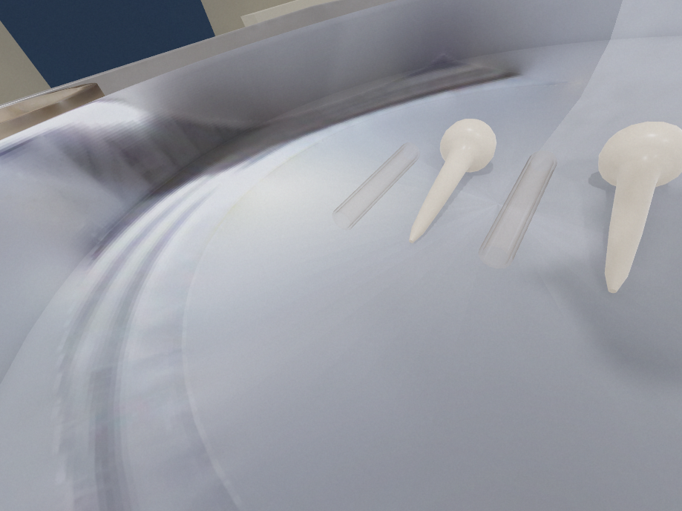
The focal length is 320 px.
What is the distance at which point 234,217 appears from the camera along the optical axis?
0.108 m

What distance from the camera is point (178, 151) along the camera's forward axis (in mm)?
123

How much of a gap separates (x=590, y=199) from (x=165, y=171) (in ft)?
0.434

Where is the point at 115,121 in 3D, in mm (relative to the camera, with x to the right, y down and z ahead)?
(-75, -45, 109)

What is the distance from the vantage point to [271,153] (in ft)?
0.441

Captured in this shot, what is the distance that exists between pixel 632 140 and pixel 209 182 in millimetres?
123

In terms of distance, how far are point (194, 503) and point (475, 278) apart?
6.1cm

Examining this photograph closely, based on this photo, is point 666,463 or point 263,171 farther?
point 263,171

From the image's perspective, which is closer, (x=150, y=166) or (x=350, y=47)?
(x=150, y=166)

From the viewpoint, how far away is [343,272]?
78 mm

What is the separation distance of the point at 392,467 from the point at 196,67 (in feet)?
0.499

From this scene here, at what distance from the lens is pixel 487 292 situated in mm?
64

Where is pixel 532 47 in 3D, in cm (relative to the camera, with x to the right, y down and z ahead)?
(8.7, -9.5, 14.4)

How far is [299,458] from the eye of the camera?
0.161 ft

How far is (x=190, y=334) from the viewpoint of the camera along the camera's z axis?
0.072 meters

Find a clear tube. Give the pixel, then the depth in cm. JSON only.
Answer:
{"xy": [521, 210], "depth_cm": 7.0}

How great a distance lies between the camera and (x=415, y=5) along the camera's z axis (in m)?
0.151

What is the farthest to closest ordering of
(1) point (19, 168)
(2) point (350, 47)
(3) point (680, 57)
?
(2) point (350, 47), (3) point (680, 57), (1) point (19, 168)
